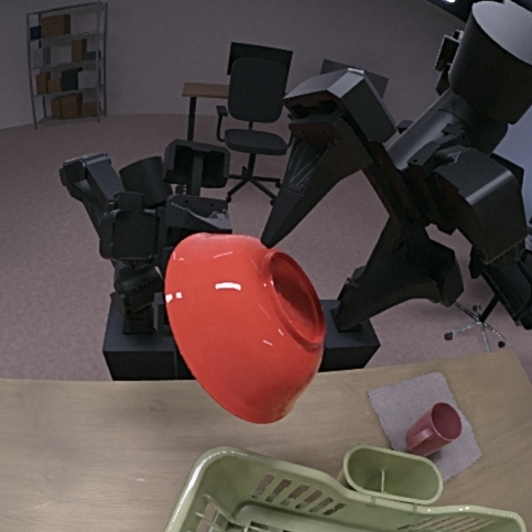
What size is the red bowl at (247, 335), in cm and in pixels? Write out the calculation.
Physical size ~ 13.3 cm
Opposite edges: (204, 233), (291, 409)
Size in pixels = sqrt((291 - 204)**2 + (409 - 233)**2) = 196 px
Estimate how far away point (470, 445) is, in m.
0.52
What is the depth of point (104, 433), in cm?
47.2
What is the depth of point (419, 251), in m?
0.21
